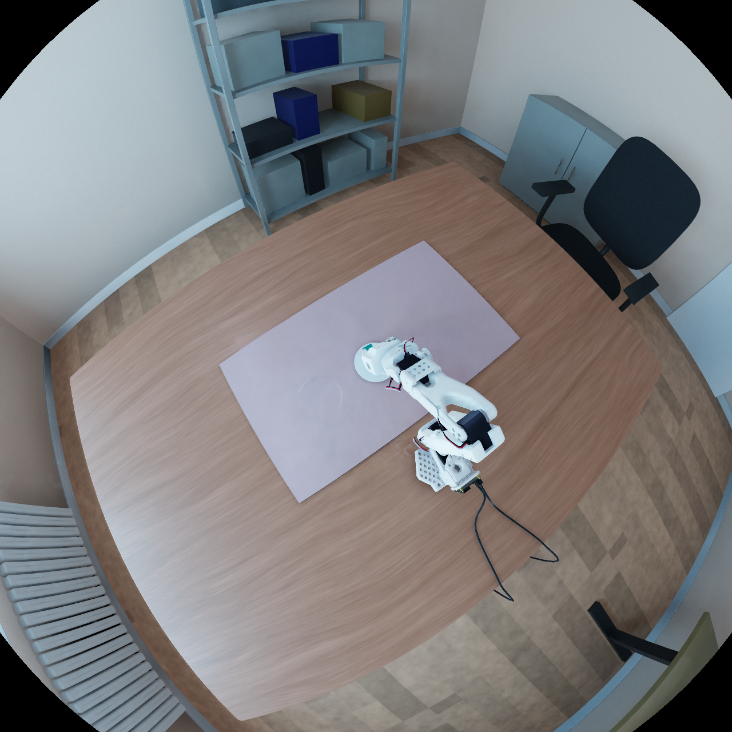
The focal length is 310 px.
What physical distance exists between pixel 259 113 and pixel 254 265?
56.92 inches

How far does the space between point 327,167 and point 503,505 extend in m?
1.996

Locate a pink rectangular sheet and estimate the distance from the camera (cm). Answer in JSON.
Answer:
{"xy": [311, 441], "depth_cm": 59.5}

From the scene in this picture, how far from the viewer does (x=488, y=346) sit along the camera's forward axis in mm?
676

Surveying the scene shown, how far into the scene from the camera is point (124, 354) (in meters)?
0.664

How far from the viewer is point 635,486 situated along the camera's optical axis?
1.204 meters

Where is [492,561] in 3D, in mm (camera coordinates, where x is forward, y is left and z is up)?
(502, -251, -391)

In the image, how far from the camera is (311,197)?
5.837ft

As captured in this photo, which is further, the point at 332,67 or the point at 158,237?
the point at 158,237

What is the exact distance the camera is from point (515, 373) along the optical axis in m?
0.653

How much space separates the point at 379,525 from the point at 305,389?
31.1 centimetres

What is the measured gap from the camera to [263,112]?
138.5 centimetres

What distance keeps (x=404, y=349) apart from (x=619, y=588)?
1894mm

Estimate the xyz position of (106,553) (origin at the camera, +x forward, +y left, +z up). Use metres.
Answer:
(1.043, 1.400, -1.012)

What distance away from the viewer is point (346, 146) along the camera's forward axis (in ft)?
5.693

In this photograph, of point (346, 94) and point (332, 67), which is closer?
point (332, 67)

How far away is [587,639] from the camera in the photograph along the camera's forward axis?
89.0 cm

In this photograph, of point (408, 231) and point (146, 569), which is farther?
point (408, 231)
